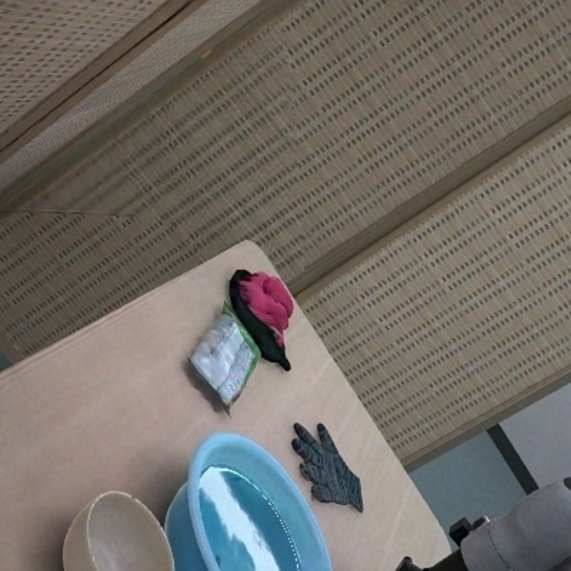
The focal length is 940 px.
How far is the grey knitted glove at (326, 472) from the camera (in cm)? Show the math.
Real size ~ 14.7 cm
Endpoints: (294, 424), (347, 503)
Size in the image = sqrt((347 - 294)**2 + (503 - 424)**2) = 95 px
Distance = focal length * real size / size in the image = 940 * 14.7 / 95 = 145.5 cm
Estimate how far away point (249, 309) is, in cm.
148.7
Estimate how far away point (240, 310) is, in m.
1.475
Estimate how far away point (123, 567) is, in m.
0.924
